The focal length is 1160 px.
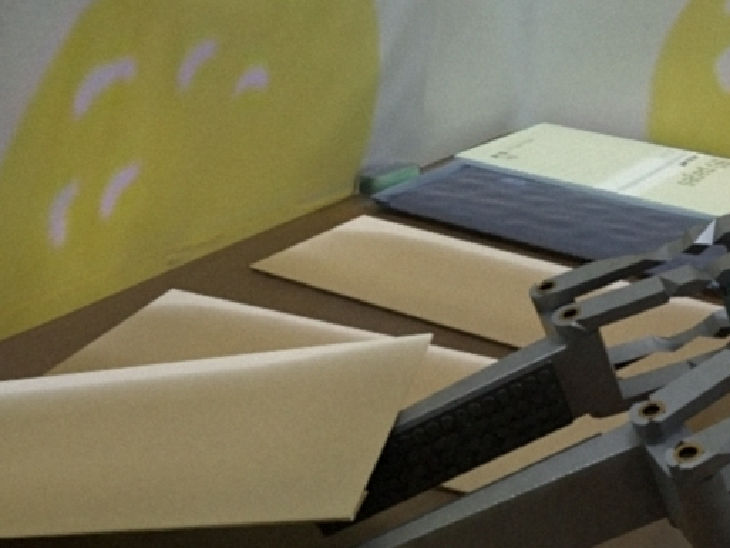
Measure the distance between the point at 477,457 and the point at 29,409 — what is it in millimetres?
146

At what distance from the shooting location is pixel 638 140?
0.839 metres

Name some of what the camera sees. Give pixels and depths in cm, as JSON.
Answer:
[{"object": "tan envelope", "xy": [127, 453], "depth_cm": 31.0}, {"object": "blue zipper pouch", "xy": [545, 204], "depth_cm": 67.6}]

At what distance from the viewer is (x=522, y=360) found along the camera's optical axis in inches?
11.93

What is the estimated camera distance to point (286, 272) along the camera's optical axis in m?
0.557

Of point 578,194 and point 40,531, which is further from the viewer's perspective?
point 578,194

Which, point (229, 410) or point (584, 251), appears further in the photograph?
point (584, 251)

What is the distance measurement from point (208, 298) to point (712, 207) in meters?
0.328

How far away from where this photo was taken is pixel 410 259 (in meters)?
0.588

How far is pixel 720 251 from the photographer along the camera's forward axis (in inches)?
24.43

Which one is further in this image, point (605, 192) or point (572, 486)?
point (605, 192)

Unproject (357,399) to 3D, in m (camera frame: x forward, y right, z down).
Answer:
(0.314, -0.002, 0.034)

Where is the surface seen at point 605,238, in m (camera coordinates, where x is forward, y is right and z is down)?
(0.625, 0.126, -0.018)

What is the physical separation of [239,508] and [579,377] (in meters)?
0.097

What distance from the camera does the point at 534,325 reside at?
20.48 inches

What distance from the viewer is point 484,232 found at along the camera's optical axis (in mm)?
634

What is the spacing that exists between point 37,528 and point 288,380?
0.294 feet

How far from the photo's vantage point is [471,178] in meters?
0.716
